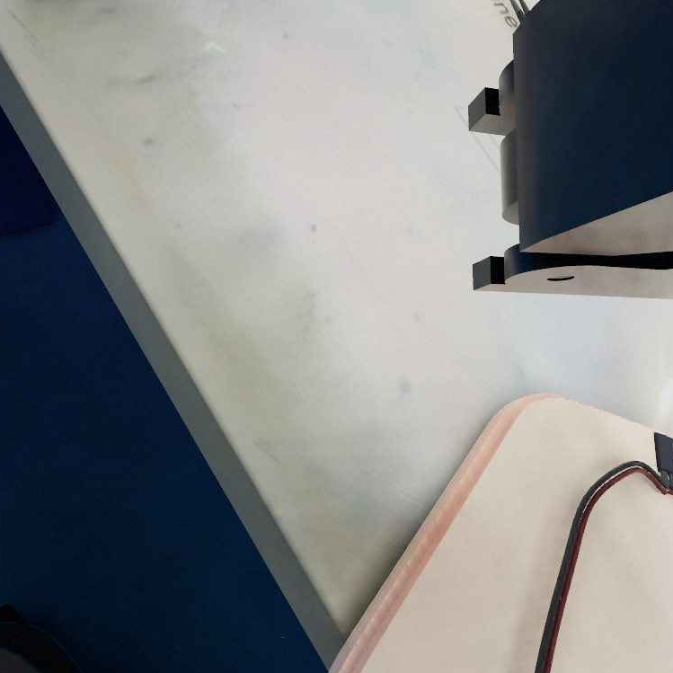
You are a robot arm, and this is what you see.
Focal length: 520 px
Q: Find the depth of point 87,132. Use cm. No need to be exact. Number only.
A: 17
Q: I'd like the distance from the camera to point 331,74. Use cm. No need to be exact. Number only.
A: 22
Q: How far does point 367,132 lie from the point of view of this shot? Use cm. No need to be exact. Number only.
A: 22
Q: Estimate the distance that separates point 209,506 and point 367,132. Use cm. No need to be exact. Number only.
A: 73
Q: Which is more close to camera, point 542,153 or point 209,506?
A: point 542,153
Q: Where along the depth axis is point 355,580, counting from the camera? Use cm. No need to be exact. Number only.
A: 14
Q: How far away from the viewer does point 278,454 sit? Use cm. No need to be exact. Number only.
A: 15
